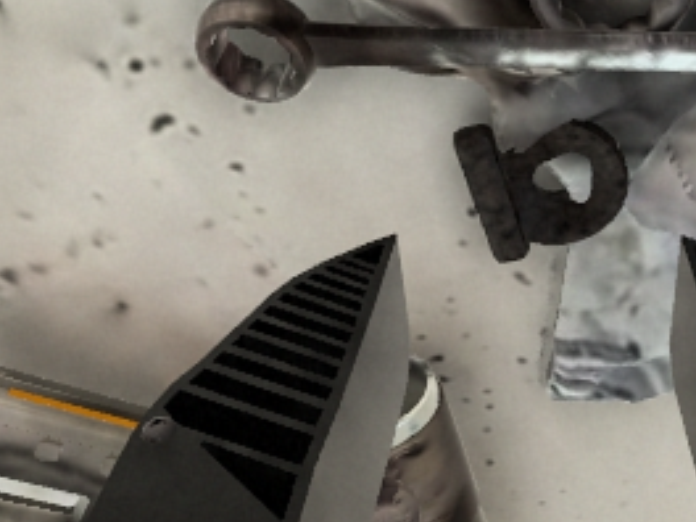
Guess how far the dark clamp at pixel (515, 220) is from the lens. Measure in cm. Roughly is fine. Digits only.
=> 18
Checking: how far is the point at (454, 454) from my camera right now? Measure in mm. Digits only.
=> 209
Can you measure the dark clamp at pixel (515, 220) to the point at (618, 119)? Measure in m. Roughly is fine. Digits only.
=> 0.03
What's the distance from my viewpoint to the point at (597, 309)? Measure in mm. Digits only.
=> 192
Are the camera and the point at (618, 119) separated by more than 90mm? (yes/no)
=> yes
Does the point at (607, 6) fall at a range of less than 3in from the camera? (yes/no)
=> no
